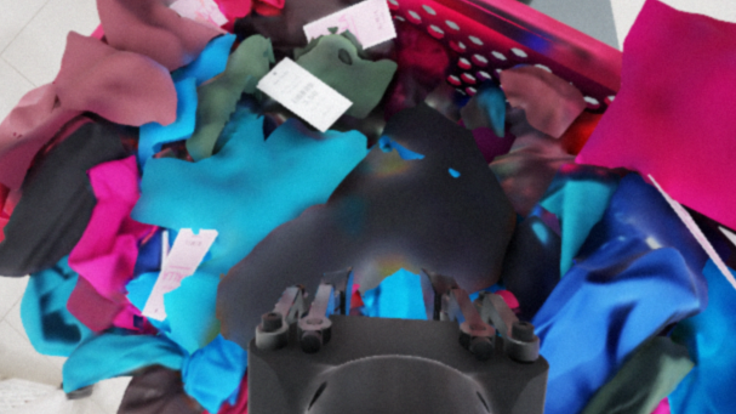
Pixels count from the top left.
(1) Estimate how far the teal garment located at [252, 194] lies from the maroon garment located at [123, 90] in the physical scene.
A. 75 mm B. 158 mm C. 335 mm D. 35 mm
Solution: B
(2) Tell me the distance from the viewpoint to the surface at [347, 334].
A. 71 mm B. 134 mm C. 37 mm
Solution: B
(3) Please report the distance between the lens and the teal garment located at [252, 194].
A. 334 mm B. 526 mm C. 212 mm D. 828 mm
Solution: A
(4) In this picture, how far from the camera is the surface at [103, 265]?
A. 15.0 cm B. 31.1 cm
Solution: B
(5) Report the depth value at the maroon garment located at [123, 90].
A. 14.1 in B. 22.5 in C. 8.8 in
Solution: A
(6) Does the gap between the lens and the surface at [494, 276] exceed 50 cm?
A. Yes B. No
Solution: B
